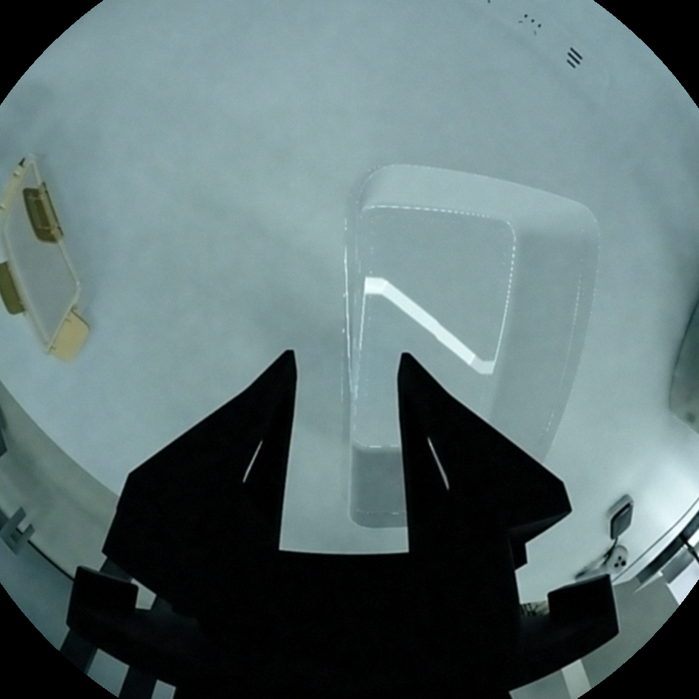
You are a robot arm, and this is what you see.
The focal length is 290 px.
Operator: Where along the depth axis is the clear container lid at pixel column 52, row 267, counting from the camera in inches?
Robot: Approx. 5.4 inches
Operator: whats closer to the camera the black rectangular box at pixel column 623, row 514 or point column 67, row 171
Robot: Point column 67, row 171
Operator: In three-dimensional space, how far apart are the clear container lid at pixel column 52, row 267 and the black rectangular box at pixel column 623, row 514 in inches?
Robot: Approx. 28.5 inches
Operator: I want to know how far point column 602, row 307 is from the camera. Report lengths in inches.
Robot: Approx. 6.5 inches
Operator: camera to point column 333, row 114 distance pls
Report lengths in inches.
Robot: Approx. 5.0 inches
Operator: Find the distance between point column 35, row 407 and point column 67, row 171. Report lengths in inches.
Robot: Approx. 11.2 inches
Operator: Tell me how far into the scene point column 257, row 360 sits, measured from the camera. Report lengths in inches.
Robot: Approx. 7.1 inches
